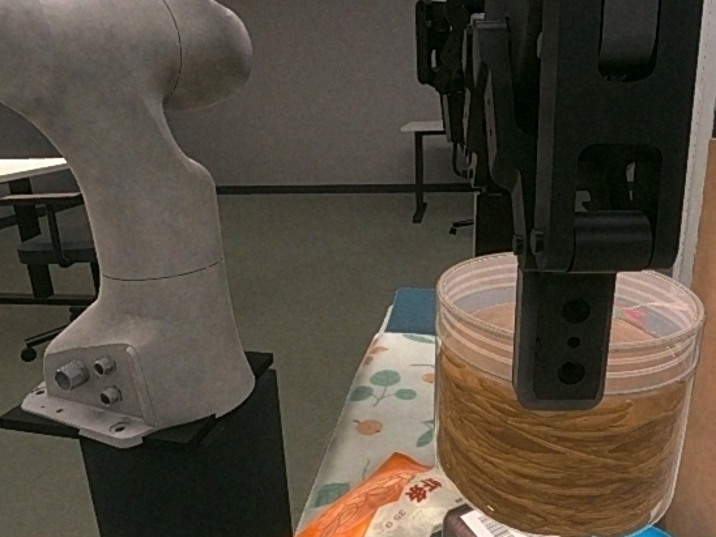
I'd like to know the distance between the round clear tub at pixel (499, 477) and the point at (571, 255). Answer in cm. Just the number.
9.1

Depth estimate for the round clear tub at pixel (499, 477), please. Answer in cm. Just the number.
16.5

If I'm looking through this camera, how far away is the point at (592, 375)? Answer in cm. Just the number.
12.9

